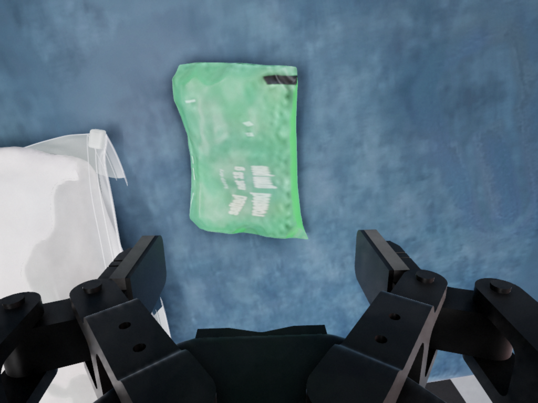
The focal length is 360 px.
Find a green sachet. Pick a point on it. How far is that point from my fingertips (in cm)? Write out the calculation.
Where the fingertips would meet: at (260, 249), depth ≈ 15.3 cm
Green sachet: at (216, 112), depth ≈ 18.7 cm
Forward = object depth − fingertip depth = 18.7 − 15.3 = 3.4 cm
Right of the fingertips ≈ -2.4 cm
Down from the fingertips ≈ -6.7 cm
Distance = √(forward² + right² + down²) = √(3.4² + (-2.4)² + (-6.7)²) = 7.9 cm
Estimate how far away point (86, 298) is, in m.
0.10
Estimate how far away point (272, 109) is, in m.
0.19
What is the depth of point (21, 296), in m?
0.10
